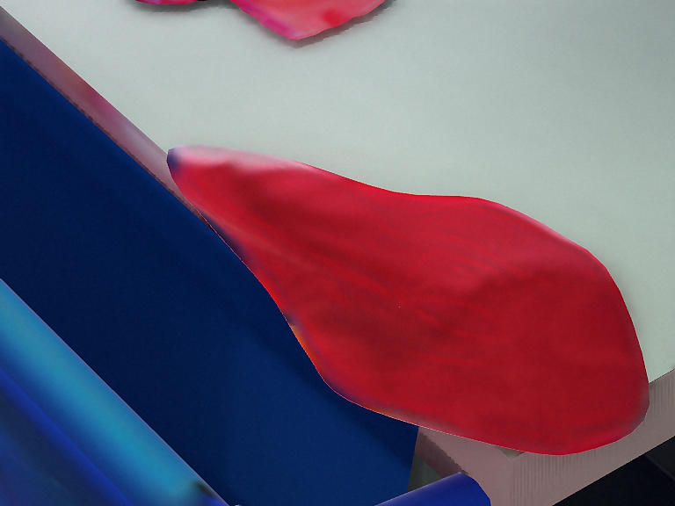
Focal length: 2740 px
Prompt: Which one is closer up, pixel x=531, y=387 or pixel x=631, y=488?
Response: pixel x=531, y=387

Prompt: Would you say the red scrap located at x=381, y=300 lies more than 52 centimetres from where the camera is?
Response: yes

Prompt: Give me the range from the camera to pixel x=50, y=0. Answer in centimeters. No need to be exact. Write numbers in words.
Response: one hundred twenty-seven centimetres

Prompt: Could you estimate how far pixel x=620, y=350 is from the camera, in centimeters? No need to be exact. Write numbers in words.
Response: one hundred ten centimetres

